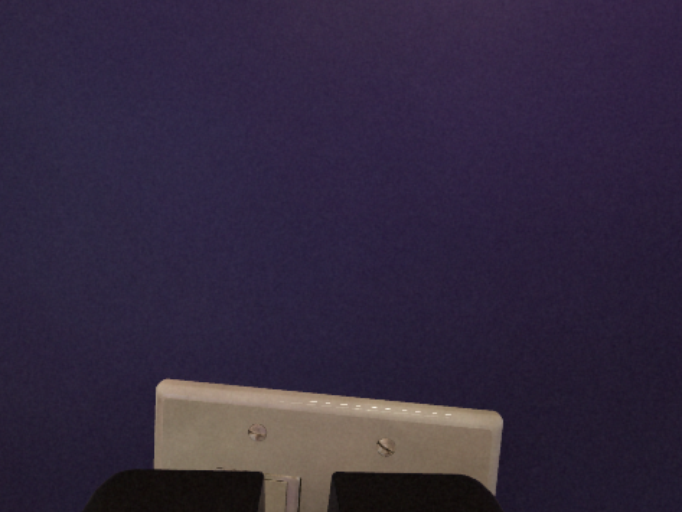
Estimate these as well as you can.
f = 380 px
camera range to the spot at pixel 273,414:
13.5 centimetres
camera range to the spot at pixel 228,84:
13.3 centimetres
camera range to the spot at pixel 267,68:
13.2 centimetres
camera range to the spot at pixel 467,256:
13.7 centimetres
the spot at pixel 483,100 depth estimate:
13.3 centimetres
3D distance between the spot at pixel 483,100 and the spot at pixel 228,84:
8.8 centimetres
